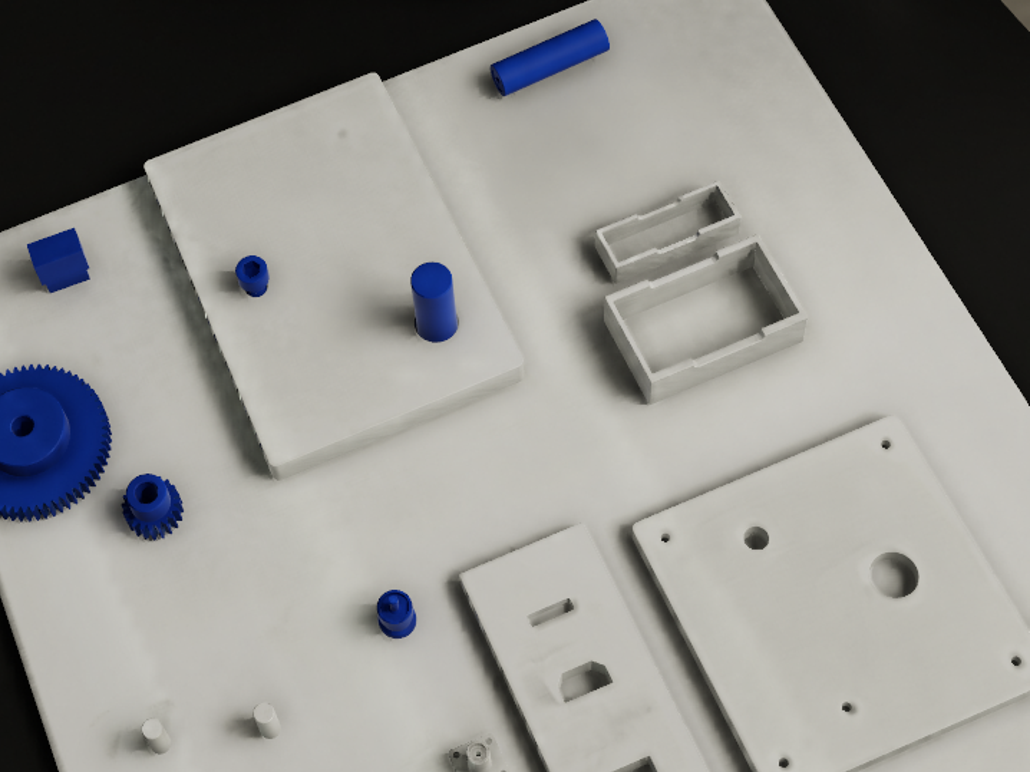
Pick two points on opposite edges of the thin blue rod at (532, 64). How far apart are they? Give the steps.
Physical span ~ 5.1 cm
Endpoints: (493, 82), (605, 33)
Span in pixels = sqrt((605 - 493)**2 + (82 - 33)**2) = 122 px
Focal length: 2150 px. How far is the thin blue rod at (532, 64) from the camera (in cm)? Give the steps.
Distance from the camera = focal length * physical span / span in pixels = 2150 * 5.1 / 122 = 89.9 cm
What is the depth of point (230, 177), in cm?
88.5
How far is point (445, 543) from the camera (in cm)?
80.6
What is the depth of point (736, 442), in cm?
81.4
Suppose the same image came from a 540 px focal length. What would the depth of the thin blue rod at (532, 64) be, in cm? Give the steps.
Distance from the camera = focal length * physical span / span in pixels = 540 * 5.1 / 122 = 22.6 cm
